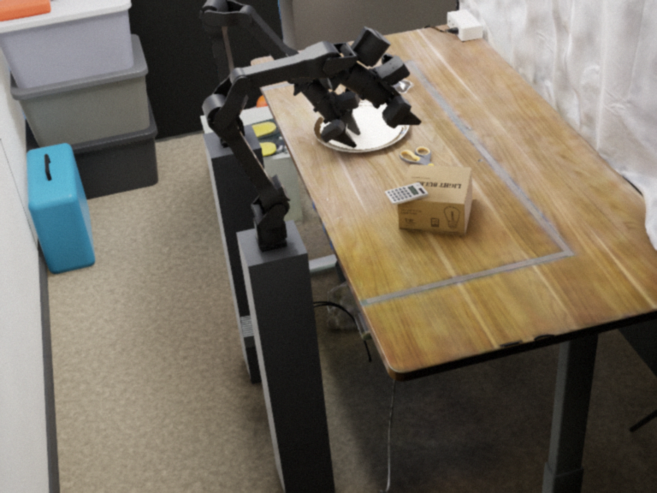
- What is the distance between the camera and the cardboard packing box seen at x=454, y=182 (m)?
- 2.12 metres
- How far from the camera would you say the white power outlet box seen at x=470, y=27 is (m)?
- 2.89 metres
- ok so the white calculator seen at x=402, y=193 and point x=457, y=420, which one is further away from the camera in this shot
- point x=457, y=420
- Distance of the white calculator seen at x=402, y=193 relative to the white power outlet box seen at x=470, y=27 (m)?
- 1.02 metres
- For point x=579, y=295 and point x=532, y=190, which is farther from the camera?
- point x=532, y=190
- What is the direct line distance between the cardboard packing box seen at x=454, y=182 and point x=395, y=221 (m)?
- 0.17 metres
- Distance from camera: which is greater, point x=325, y=374 or point x=311, y=315?
- point x=325, y=374
